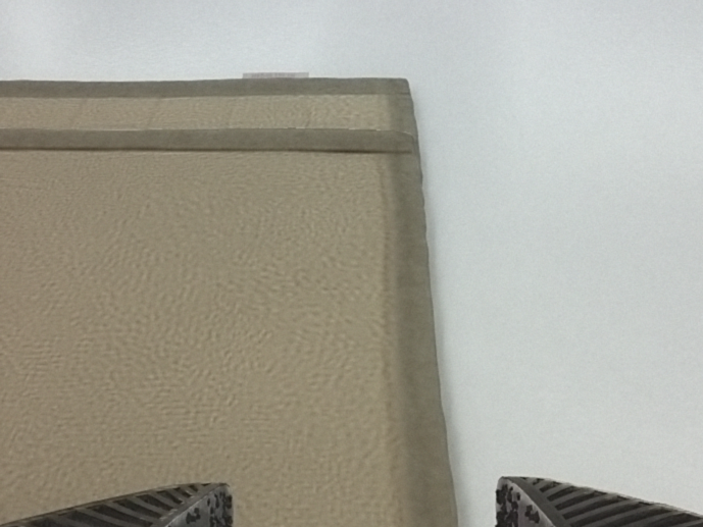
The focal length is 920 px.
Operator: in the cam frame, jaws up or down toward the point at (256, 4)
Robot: up
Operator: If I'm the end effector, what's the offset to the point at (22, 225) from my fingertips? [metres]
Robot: 0.110 m left, 0.032 m up and 0.142 m forward
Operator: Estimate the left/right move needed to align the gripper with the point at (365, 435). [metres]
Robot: 0.002 m left
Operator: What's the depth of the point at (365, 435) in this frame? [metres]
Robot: about 0.214 m
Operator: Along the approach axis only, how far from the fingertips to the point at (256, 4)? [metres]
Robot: about 0.324 m
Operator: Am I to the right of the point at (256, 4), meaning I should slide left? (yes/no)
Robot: yes
